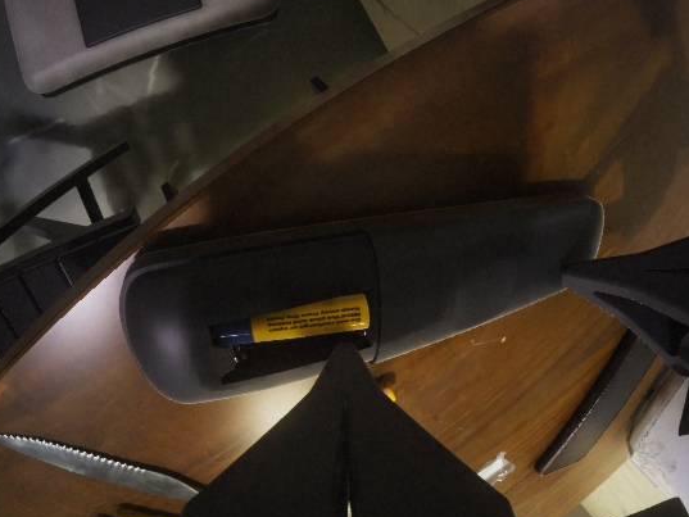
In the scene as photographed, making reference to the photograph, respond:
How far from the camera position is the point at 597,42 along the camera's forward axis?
0.132 m

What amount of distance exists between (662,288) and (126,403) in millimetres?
201

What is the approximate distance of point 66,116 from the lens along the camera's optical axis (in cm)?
66.4

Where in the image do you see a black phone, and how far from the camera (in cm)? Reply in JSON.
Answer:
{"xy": [626, 368], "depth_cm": 25.9}

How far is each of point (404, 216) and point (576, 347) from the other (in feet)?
0.585

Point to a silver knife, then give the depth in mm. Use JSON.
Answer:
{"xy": [45, 449], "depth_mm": 127}

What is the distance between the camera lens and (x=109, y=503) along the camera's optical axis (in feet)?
0.508

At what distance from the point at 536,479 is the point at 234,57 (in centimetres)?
86.7

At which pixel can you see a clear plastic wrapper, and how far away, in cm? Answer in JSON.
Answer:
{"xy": [490, 472], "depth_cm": 26.6}

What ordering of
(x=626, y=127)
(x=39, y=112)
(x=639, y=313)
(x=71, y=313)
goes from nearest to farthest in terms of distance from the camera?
(x=71, y=313)
(x=639, y=313)
(x=626, y=127)
(x=39, y=112)

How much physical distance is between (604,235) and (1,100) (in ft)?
3.309

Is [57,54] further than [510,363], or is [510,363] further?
[57,54]

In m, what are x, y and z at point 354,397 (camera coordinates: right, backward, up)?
(0.002, -0.077, -0.028)

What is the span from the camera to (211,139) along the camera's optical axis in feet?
2.634

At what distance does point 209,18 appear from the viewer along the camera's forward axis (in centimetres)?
54.3

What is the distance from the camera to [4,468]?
126 mm

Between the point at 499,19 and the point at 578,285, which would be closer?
the point at 499,19

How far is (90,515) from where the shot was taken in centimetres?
15.5

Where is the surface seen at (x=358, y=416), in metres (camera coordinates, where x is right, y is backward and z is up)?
(0.002, -0.069, -0.029)

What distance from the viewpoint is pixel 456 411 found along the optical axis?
20.6 cm
